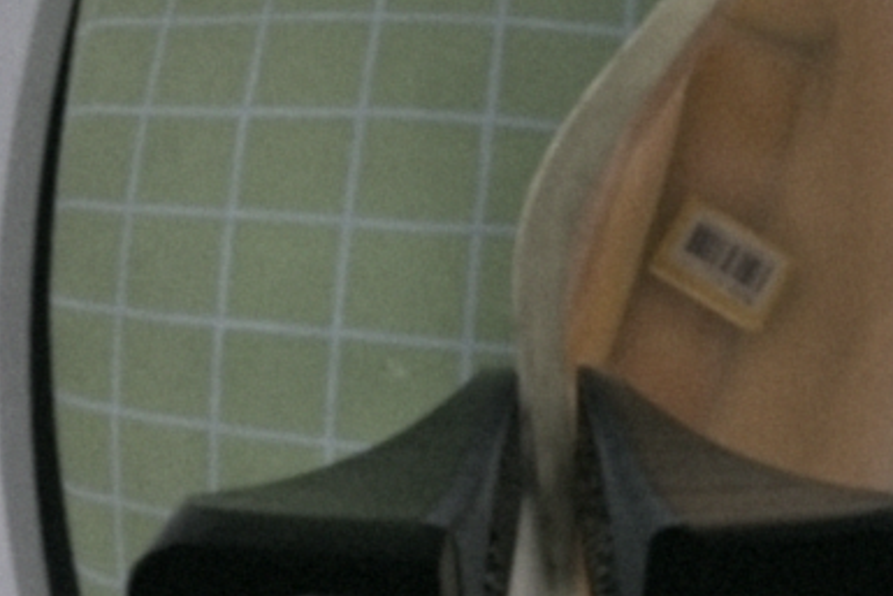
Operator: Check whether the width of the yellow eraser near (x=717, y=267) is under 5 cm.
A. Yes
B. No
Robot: A. Yes
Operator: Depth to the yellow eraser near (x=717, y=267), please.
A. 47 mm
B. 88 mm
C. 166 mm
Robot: C. 166 mm
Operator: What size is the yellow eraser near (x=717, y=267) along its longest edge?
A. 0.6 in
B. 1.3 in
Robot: B. 1.3 in
